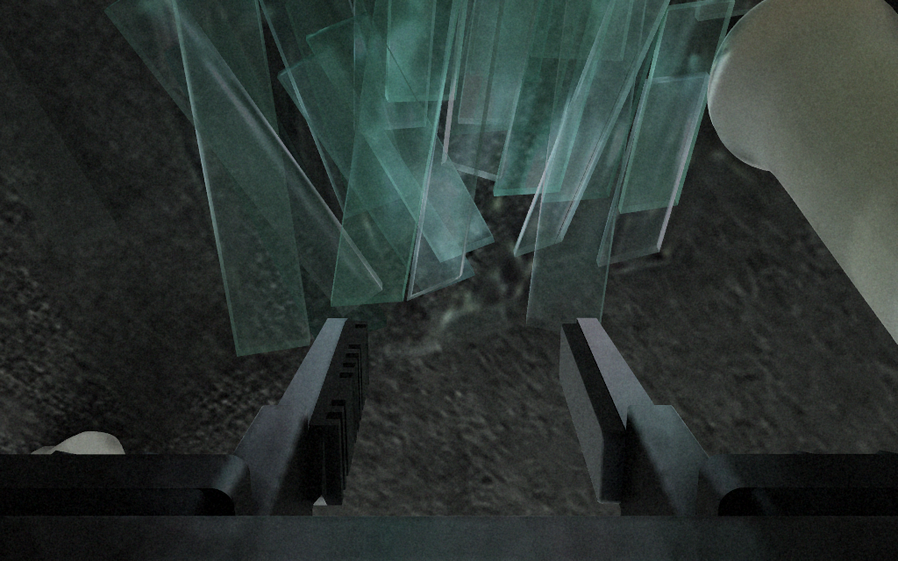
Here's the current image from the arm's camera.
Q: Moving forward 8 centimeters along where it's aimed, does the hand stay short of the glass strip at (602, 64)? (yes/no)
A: Yes.
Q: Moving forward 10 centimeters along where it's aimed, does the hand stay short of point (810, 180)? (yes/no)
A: No.
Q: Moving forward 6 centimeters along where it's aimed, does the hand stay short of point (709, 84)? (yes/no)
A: Yes.
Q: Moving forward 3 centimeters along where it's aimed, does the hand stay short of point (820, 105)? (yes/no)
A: Yes.
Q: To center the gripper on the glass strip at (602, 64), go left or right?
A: right
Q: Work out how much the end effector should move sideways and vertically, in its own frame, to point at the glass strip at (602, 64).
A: Right by 4.2 centimeters, then up by 4.6 centimeters.
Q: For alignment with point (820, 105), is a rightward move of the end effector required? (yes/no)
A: Yes.
